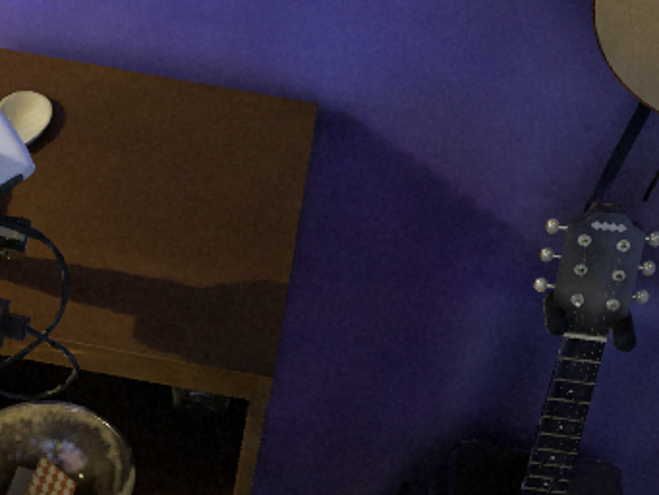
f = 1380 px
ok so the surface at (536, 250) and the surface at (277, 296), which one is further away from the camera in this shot the surface at (536, 250)
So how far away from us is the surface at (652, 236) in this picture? approximately 1.4 m
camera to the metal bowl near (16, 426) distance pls approximately 1.5 m
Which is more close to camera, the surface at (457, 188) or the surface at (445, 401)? the surface at (457, 188)
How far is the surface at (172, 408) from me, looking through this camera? approximately 1.6 m
